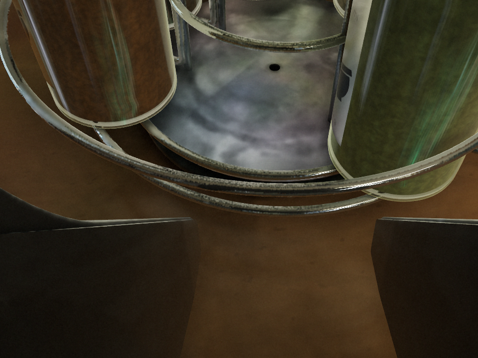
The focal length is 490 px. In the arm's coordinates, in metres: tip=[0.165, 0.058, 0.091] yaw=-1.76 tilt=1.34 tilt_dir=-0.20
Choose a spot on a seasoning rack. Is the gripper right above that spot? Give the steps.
Seasoning rack: pixel (263, 73)
Where the gripper would land: (279, 300)
Error right in the picture ~ -0.006 m
Error up in the picture ~ 0.091 m
Picture right, in the arm's axes = (cos(yaw), sin(yaw)) = (cos(-1.76), sin(-1.76)) = (-0.188, -0.982)
Picture up, in the arm's axes = (-sin(yaw), cos(yaw)) = (0.982, -0.188)
Move = error right * picture right + error up * picture up = -0.006 * (-0.188, -0.982) + 0.091 * (0.982, -0.188) = (0.090, -0.011) m
Goal = tip + move = (0.165, 0.058) + (0.090, -0.011) = (0.255, 0.047) m
Length of the move = sqrt(0.090**2 + (-0.011)**2) = 0.091 m
Lined up (within 0.02 m)? 0.091 >= 0.02, so no
